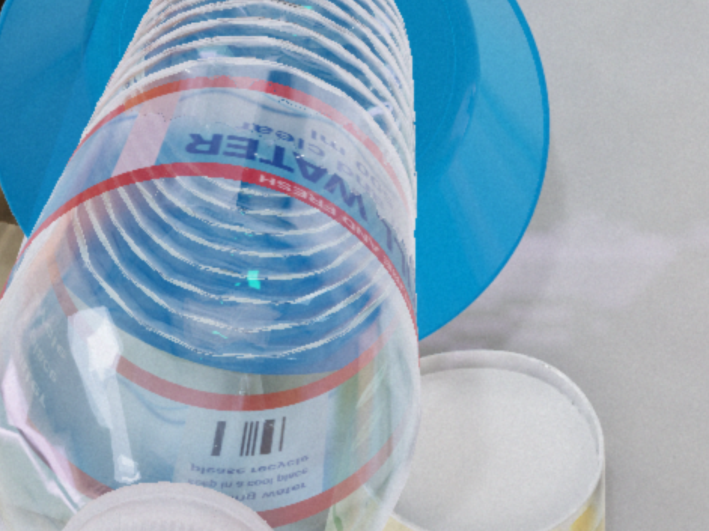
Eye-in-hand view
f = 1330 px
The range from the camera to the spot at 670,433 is 37.5 centimetres.
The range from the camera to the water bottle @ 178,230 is 17.2 centimetres.
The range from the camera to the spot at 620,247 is 34.6 centimetres.
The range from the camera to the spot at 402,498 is 29.6 centimetres.
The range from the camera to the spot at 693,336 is 35.9 centimetres.
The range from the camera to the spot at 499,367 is 32.3 centimetres.
